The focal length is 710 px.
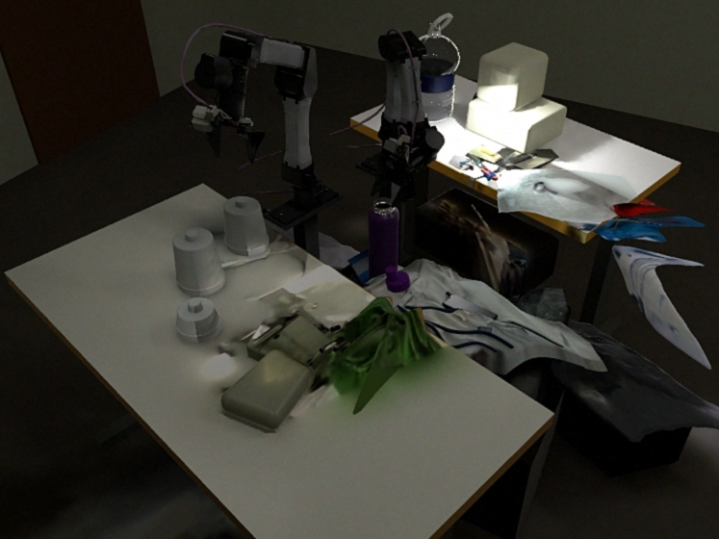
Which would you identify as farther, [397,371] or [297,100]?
[297,100]

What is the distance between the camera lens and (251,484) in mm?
1367

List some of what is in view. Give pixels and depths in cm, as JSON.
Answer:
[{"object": "short tapered cylinder", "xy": [205, 317], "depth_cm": 164.6}, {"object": "grey-white sheet", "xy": [597, 195], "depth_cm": 203.9}, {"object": "green cloth", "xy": [393, 351], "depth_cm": 161.6}]

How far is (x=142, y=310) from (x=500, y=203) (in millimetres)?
1038

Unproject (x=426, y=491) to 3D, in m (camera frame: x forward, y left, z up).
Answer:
(1.344, -0.129, -0.424)

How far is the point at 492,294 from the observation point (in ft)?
6.29

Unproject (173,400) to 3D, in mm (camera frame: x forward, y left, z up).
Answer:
(1535, 399, -283)

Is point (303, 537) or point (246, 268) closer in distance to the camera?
point (303, 537)

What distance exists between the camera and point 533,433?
56.80 inches

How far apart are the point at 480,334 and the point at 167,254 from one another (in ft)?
2.85

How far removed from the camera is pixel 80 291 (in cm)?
182.6

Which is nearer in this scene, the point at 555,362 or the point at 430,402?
the point at 430,402

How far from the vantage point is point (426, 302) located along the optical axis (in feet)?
6.04

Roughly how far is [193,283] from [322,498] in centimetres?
68.4

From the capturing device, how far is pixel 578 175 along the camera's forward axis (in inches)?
84.27

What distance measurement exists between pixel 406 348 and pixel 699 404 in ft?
3.34

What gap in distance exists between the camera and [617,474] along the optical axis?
2.15 m

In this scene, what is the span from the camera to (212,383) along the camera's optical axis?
1.57 meters
